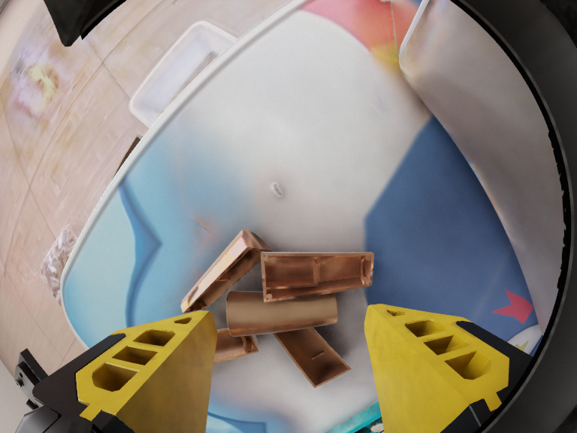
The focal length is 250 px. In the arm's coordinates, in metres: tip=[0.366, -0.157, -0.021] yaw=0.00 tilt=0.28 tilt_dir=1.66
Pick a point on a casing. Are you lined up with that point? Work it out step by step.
Casing: pixel (309, 349)
Going straight down, the gripper lands at: (290, 310)
Error right in the picture ≈ 0.009 m
Error up in the picture ≈ -0.030 m
Picture right, in the arm's axes = (cos(yaw), sin(yaw)) = (cos(0.00), sin(0.00)) = (1.000, 0.000)
Picture up, in the arm's axes = (-sin(yaw), cos(yaw)) = (0.000, 1.000)
Move = error right * picture right + error up * picture up = 0.009 * (1.000, 0.000) + (-0.030) * (0.000, 1.000) = (0.009, -0.030) m
Goal = tip + move = (0.366, -0.157) + (0.009, -0.030) = (0.375, -0.187) m
Length of the move = sqrt(0.009^2 + (-0.030)^2) = 0.031 m
Lined up (within 0.02 m)? 0.031 >= 0.02, so no
